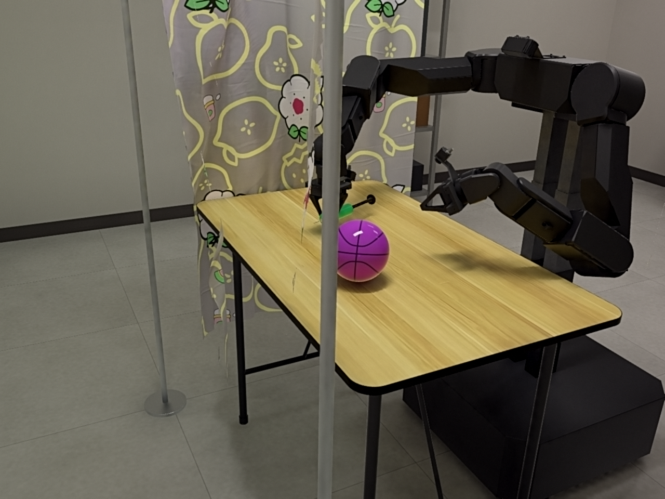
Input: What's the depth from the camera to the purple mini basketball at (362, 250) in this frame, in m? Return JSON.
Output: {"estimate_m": 1.26}
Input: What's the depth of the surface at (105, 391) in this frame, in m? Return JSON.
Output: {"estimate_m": 2.18}
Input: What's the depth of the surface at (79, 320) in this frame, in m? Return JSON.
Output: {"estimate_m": 2.63}
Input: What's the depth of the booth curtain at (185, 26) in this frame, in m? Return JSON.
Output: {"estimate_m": 1.56}
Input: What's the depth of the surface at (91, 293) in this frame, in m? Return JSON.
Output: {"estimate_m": 2.85}
